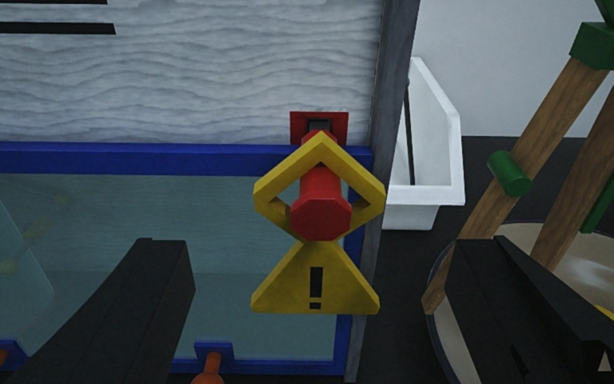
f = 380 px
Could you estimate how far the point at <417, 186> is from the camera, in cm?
Roughly 34.2cm
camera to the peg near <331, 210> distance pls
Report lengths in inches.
Roughly 4.6in
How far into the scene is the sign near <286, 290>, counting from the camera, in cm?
Roughly 17.5cm
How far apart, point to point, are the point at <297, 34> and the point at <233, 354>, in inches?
Roughly 8.2in
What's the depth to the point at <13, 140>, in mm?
Roughly 165mm
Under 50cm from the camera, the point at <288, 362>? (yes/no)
Yes
